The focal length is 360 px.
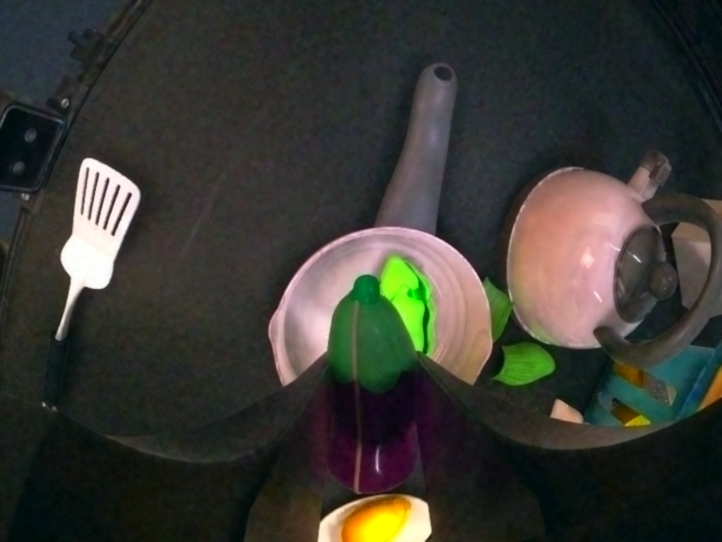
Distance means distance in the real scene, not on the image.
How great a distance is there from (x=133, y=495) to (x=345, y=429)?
99mm

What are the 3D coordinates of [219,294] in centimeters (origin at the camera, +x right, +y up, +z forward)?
(-7.8, -1.3, 18.7)

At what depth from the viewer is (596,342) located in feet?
0.592

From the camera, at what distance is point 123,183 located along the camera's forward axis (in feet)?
0.490

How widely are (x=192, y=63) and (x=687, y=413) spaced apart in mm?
368

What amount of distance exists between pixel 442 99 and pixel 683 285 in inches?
12.57

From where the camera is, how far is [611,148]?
0.223 m

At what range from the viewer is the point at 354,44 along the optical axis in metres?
0.175

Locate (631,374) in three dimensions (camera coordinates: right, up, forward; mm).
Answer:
(231, -89, 236)

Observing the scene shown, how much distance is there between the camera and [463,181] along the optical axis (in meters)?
0.203

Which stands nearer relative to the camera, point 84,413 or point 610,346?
point 610,346

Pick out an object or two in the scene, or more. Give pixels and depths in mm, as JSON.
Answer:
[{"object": "white toy slotted spatula", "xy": [99, 255], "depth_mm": 165}, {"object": "toy eggplant", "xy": [387, 456], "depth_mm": 105}, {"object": "white toy kettle", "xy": [565, 296], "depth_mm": 171}, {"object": "kettle lid", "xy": [643, 274], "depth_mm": 151}]

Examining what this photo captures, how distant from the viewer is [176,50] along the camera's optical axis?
15.5 centimetres

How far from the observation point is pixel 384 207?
0.572ft

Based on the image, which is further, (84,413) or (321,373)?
(84,413)

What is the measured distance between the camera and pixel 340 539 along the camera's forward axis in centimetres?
23.5

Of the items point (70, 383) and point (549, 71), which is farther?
point (549, 71)

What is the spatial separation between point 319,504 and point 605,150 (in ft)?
0.955
